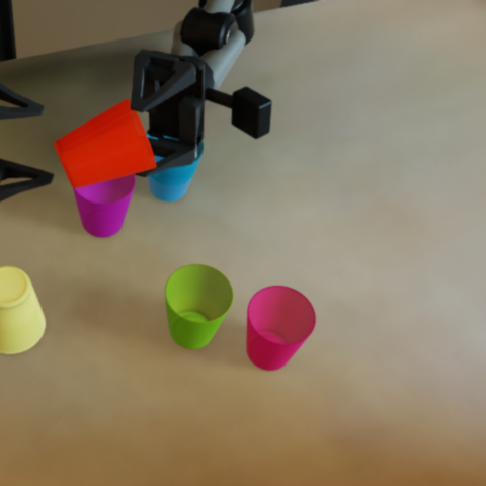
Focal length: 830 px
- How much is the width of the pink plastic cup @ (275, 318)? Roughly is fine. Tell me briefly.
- 8 cm, roughly.
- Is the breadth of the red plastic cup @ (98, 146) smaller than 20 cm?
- Yes
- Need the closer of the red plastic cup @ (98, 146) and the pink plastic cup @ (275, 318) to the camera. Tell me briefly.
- Looks like the red plastic cup.
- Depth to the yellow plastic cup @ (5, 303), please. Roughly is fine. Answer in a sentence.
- Its depth is about 88 cm.
